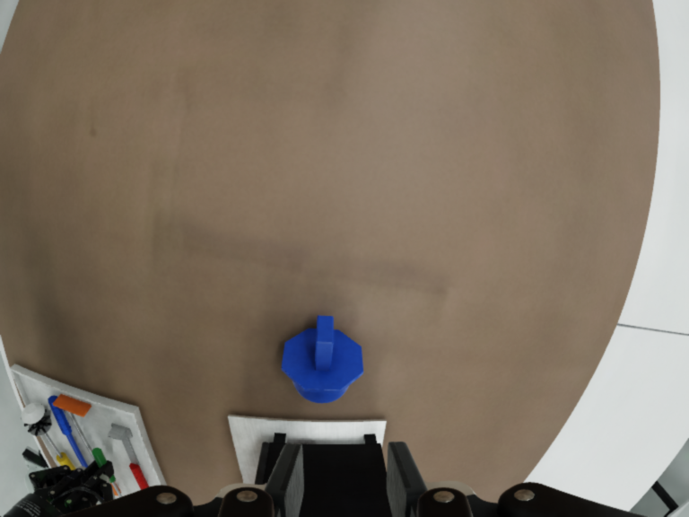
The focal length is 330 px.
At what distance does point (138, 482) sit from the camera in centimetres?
30.6

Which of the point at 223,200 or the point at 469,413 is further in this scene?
the point at 469,413

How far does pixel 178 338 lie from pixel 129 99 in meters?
0.22

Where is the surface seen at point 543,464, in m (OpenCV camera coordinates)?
(0.304, 0.315, 0.362)

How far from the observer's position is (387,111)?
230mm

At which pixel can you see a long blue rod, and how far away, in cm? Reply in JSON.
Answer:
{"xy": [61, 416], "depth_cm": 27.7}

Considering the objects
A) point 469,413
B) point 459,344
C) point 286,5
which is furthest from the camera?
point 469,413

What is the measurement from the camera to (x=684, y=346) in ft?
1.10

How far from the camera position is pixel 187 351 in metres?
0.27

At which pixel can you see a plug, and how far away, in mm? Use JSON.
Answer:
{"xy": [340, 360], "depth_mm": 243}

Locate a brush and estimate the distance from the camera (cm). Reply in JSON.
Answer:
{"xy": [35, 411], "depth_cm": 25.9}

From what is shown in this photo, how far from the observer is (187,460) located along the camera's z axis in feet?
1.04

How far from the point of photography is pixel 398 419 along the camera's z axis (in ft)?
1.01

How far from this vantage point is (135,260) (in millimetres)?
245

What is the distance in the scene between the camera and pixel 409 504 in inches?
2.52

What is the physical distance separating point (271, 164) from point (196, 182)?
0.06 metres

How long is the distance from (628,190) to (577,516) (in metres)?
0.37

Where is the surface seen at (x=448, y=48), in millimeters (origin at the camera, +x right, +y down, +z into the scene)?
(85, -171, 218)

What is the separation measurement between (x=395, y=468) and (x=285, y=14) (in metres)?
0.29

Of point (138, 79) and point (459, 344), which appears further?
point (459, 344)
